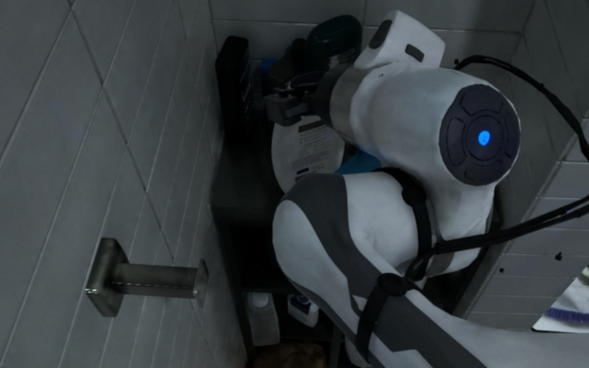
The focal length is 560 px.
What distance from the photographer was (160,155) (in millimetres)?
608

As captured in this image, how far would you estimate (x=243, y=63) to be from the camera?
82.1cm

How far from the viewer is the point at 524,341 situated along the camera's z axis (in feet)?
1.02

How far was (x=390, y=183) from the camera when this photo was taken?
0.45 m

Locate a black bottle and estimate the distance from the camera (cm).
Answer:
(238,110), 86.2 cm

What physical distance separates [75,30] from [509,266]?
73.2cm

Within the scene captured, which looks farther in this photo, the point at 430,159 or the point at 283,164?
the point at 283,164

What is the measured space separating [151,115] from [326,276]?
276mm

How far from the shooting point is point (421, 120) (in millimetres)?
400

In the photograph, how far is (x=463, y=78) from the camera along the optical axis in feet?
1.32

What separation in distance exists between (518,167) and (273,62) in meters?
0.39

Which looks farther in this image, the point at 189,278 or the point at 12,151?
the point at 189,278

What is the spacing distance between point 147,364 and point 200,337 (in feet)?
0.89

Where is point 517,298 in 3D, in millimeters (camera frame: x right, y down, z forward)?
(388, 199, 976)

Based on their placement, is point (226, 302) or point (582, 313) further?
point (582, 313)

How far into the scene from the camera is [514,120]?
402mm

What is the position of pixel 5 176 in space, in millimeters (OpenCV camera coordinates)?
(-163, -4, 315)

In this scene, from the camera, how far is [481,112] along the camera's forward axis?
39.0 cm
